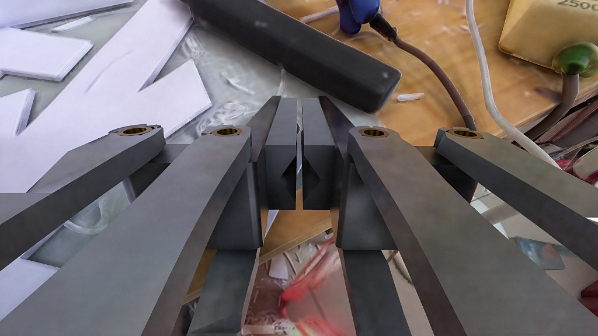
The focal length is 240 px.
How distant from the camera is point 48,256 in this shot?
96 mm

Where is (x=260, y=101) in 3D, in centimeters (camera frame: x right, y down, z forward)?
(-2.1, -3.7, 13.6)

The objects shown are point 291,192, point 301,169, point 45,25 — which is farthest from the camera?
point 45,25

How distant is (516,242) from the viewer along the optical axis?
79.5cm

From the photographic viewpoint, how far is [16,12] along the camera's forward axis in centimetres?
15.6

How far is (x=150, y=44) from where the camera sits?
0.152 metres

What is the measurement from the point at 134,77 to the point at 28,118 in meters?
0.056

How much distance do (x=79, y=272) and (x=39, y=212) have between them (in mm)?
15

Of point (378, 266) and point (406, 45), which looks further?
point (406, 45)

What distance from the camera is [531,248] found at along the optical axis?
30.99 inches

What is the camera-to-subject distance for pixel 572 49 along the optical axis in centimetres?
13.7

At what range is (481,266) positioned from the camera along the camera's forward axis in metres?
0.019

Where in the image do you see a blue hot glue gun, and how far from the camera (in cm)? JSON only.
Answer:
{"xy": [354, 12], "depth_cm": 15.3}

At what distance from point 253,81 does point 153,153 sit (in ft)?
0.355

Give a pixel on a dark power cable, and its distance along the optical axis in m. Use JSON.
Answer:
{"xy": [401, 44], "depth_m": 0.152}

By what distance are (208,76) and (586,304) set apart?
111.5 cm

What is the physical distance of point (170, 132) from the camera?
0.397 ft

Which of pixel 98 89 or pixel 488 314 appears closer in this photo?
pixel 488 314

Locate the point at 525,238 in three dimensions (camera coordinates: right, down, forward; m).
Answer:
(0.743, 0.231, 0.803)
